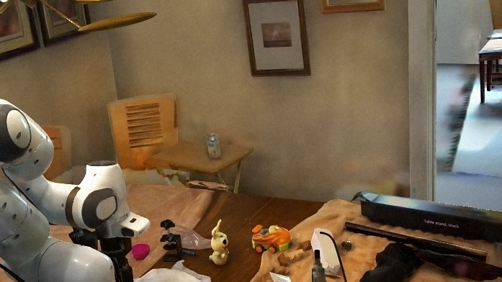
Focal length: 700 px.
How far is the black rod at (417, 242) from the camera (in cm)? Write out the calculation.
Actual size ≈ 43.5 cm
Edges: (345, 227), (486, 257)
Apparent size = √((486 - 345)² + (257 - 227)²) = 144 px
Distance from the camera = focal length × actual size / apparent size = 700 × 43.5 / 144 = 211.5 cm
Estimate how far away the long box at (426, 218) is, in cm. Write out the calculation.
Actual size ≈ 9.2 cm
Edges: (424, 230), (430, 201)
Apparent size = √((430 - 424)² + (230 - 201)²) = 30 px
Distance from the camera = focal length × actual size / apparent size = 700 × 9.2 / 30 = 214.7 cm
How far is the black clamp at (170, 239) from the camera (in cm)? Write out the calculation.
Actual size ≈ 13.3 cm
Edges: (168, 219), (173, 261)
Apparent size = √((173 - 168)² + (261 - 219)²) = 42 px
Distance from the camera = focal length × actual size / apparent size = 700 × 13.3 / 42 = 221.7 cm
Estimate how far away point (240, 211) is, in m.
2.459
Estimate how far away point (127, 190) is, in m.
2.744
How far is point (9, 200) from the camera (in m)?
1.234
